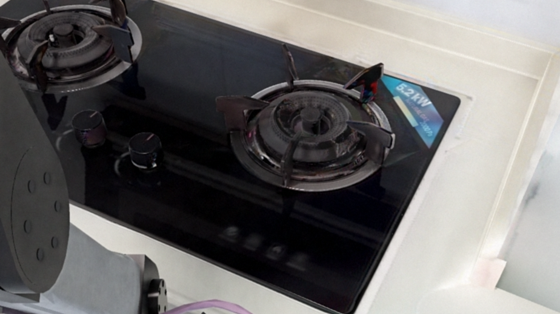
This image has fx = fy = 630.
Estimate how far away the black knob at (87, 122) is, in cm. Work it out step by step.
Real size ~ 4.5 cm
Edge pixels: (83, 110), (94, 143)
Size in the image = sqrt((94 - 83)**2 + (143 - 110)**2) = 35 px
Depth = focal length * real size / size in the image = 630 * 4.5 / 35 = 81.0 cm
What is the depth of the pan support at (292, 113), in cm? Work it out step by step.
Real size ~ 21.4 cm
Edge pixels: (226, 126), (375, 98)
Size in the image = sqrt((375 - 226)**2 + (126 - 98)**2) = 152 px
Depth = focal length * real size / size in the image = 630 * 21.4 / 152 = 88.7 cm
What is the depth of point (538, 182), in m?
0.58
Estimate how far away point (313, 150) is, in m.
0.79
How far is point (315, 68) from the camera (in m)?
0.93
